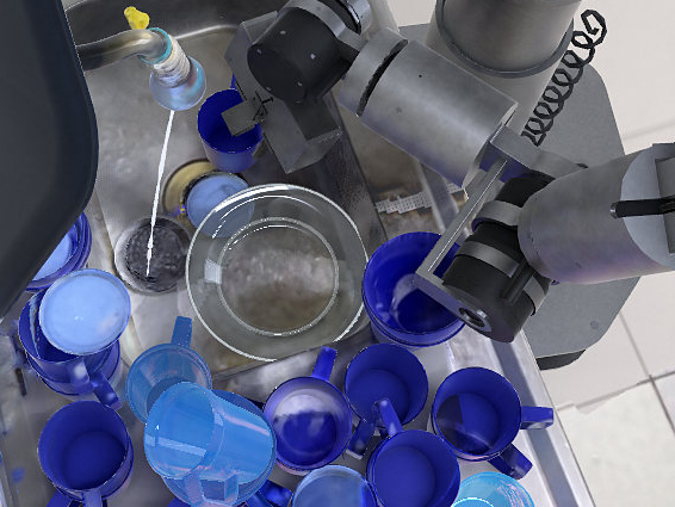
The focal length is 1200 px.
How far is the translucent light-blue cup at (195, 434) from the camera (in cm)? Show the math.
True span: about 10.8 cm
Opposite edges: (157, 399), (248, 482)
Span in pixels = sqrt((248 - 157)^2 + (482 - 399)^2) = 123 px
Distance = focal length * true span / span in pixels = 1200 * 10.8 / 123 = 105.4 cm
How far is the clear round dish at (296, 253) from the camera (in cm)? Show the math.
True span: about 20.6 cm
Opposite edges: (189, 298), (361, 241)
Span in pixels = sqrt((361 - 189)^2 + (298 - 241)^2) = 181 px
Distance = focal length * true span / span in pixels = 1200 * 20.6 / 181 = 136.6 cm
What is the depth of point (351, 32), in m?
1.030
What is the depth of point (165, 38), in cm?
91.1
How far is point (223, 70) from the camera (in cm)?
148.6
